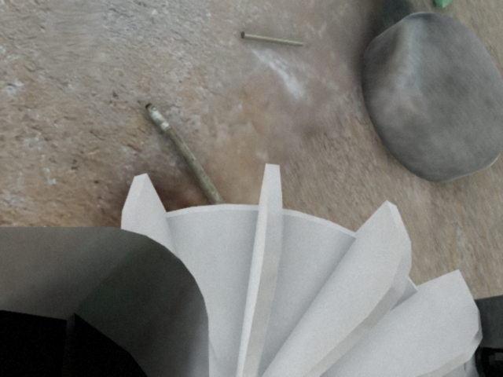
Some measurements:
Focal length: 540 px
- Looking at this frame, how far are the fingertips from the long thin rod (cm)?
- 14.5 centimetres
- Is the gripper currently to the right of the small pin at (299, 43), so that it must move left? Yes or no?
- no
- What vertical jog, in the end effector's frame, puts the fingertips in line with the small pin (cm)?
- 9.4 centimetres up
